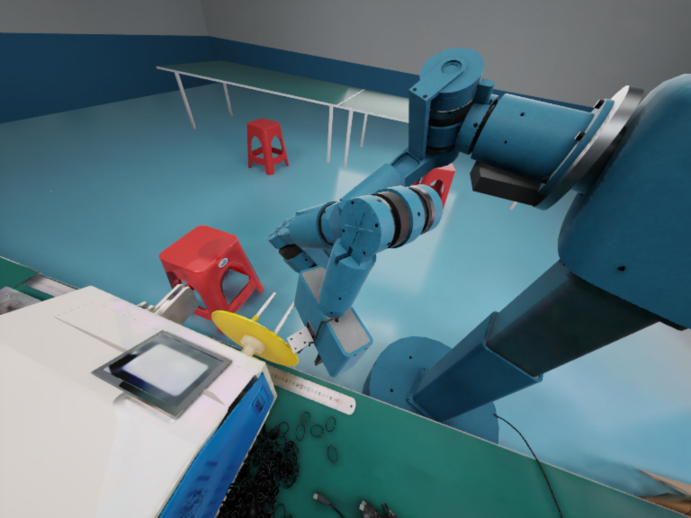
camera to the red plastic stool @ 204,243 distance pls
47.4 in.
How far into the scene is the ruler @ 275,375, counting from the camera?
23.0 in.
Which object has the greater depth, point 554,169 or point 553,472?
Point 553,472.
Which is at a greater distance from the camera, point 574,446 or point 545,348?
Point 574,446.
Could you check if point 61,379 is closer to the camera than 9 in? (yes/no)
No.
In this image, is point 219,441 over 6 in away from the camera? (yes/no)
Yes.
